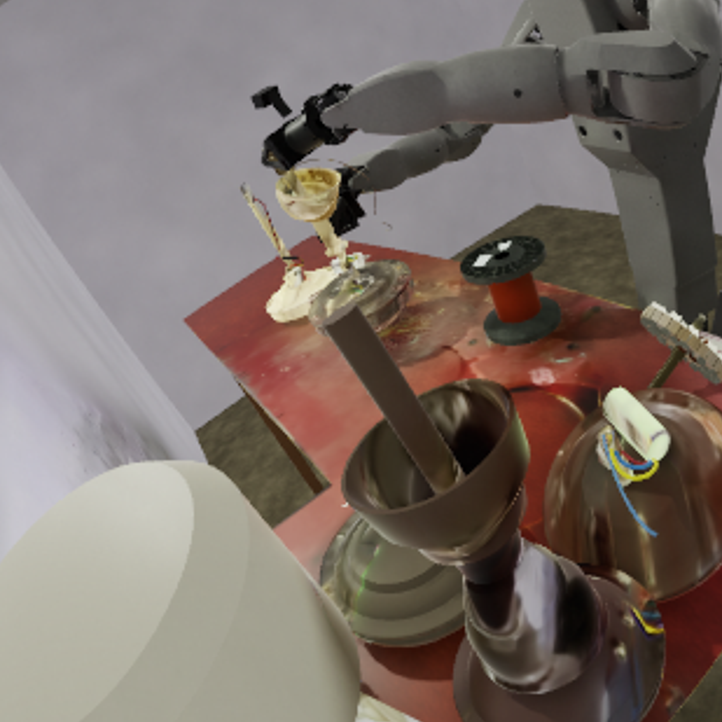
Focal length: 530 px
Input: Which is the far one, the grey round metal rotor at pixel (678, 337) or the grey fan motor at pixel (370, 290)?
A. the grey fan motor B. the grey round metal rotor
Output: A
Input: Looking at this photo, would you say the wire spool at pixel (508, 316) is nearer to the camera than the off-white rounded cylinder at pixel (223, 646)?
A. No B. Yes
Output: A
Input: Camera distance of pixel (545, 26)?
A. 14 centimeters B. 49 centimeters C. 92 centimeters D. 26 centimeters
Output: C
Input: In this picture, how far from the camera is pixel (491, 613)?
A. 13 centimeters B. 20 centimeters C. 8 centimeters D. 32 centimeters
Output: D
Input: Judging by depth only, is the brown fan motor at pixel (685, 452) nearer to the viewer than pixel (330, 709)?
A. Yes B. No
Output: B
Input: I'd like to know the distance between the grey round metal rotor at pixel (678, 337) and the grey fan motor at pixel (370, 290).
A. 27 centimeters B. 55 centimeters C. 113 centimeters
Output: B
